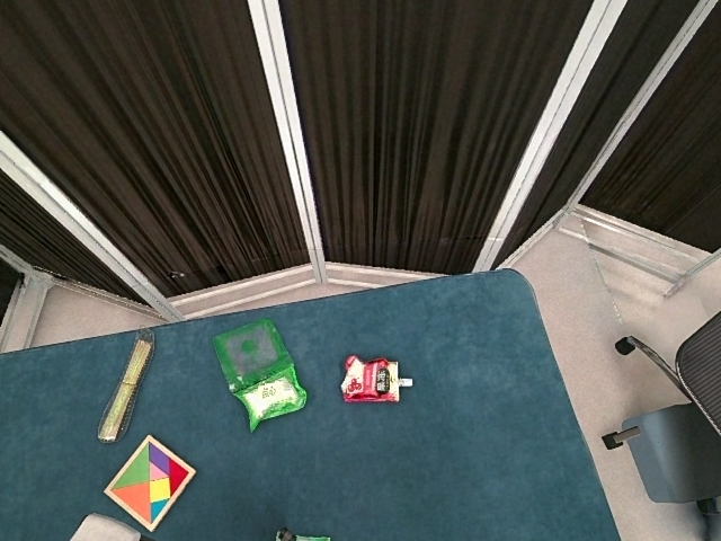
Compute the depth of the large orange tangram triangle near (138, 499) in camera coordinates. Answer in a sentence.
The large orange tangram triangle near (138, 499) sits 0.884m from the camera.
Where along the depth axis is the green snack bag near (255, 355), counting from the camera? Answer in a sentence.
From the viewpoint of this photo, the green snack bag near (255, 355) is 0.995m away.
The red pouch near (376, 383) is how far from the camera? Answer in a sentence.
From the lens, the red pouch near (376, 383) is about 0.945m away.
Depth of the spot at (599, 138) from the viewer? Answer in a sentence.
The spot at (599, 138) is at a depth of 1.360m.
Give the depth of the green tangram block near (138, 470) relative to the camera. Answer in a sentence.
The depth of the green tangram block near (138, 470) is 0.905m.
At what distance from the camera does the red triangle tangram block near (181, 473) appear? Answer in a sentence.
The red triangle tangram block near (181, 473) sits 0.901m from the camera.
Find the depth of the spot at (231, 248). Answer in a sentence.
Relative to the camera, the spot at (231, 248) sits at a depth of 1.474m.
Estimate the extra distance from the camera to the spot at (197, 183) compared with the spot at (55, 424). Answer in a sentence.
The distance from the camera to the spot at (197, 183) exceeds that to the spot at (55, 424) by 0.220m.
